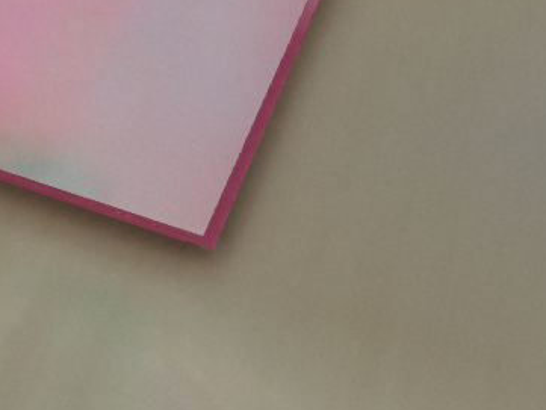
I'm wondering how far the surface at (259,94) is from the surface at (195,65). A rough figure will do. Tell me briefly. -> 3 centimeters or so.
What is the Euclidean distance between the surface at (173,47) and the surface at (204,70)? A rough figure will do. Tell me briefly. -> Around 2 centimeters.
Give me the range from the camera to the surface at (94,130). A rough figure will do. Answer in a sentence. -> The depth is 49 centimeters.
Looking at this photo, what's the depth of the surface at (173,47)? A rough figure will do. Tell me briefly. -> 52 centimeters, roughly.
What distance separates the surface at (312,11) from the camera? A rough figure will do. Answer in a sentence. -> It's about 55 centimeters away.
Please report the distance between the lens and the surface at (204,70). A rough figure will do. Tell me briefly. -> Approximately 51 centimeters.
